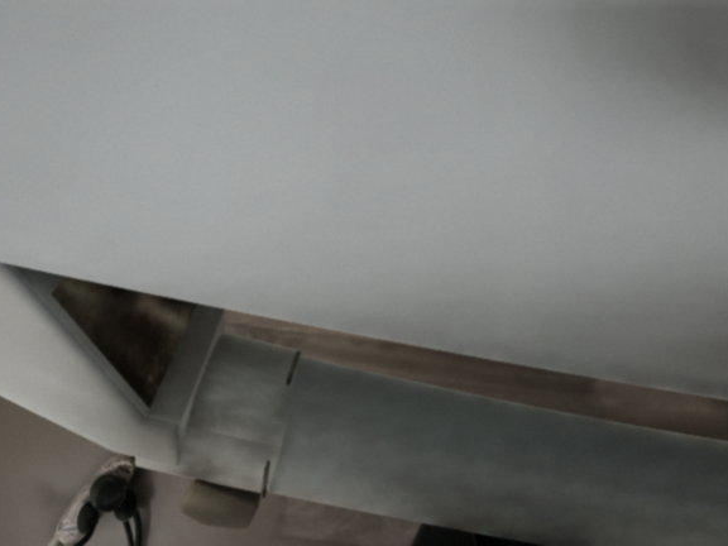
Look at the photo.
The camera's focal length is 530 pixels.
(1) Please report the distance between the lens and pixel 547,152. (Unit: centimeters) Round it.
Solution: 5
(2) Please verify whether the lens is less than 30 centimeters from pixel 110,484.
Solution: Nope.
(3) How far away from the viewer does pixel 82,343 sit? (Unit: centimeters) Round it.
Solution: 7
(4) Pick the farther one: pixel 542,499 or pixel 13,469.
Solution: pixel 13,469
(5) Need depth of pixel 664,61 from the camera. (Unit: centimeters) Round it.
Solution: 4
(6) Give the depth of pixel 157,536 relative to the camera. (Unit: centimeters) Round it.
Solution: 67
